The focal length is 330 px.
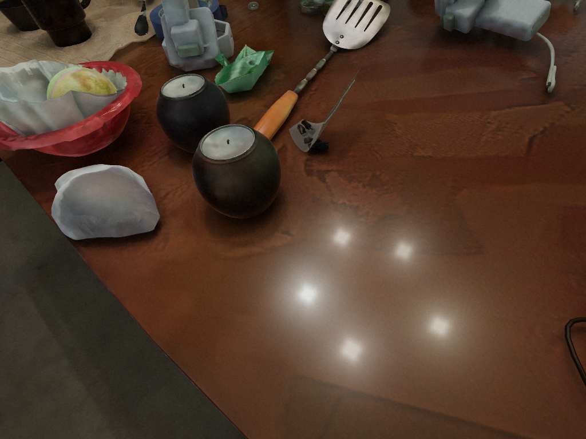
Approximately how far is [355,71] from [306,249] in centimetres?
25.1

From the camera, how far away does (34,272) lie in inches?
48.51

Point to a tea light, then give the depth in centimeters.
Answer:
(226, 148), 23.0 centimeters

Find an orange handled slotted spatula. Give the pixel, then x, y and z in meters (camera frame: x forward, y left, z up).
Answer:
(284, 105), at (0.333, 0.008, 0.116)

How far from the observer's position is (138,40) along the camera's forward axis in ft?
1.63

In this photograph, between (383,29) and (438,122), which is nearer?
(438,122)

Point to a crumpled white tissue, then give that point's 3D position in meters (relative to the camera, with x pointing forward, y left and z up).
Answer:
(98, 211), at (0.245, 0.146, 0.006)

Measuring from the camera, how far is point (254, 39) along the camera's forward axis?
471 mm

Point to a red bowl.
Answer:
(113, 124)

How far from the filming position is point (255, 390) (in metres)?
0.18

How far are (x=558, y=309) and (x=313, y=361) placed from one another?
14.6 cm

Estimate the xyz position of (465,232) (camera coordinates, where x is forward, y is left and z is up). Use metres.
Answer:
(0.232, -0.122, -0.009)

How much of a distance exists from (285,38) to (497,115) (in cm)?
29.9

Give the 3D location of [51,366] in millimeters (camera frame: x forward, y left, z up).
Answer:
(1001, 738, -448)

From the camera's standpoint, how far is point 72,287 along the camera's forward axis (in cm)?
116.8

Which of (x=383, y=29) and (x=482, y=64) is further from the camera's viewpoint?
(x=383, y=29)

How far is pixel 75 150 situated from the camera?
0.32 metres

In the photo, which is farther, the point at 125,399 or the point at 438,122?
the point at 125,399

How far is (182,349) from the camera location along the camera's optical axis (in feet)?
0.67

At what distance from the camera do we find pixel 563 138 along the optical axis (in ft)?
0.91

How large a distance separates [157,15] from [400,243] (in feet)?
1.67
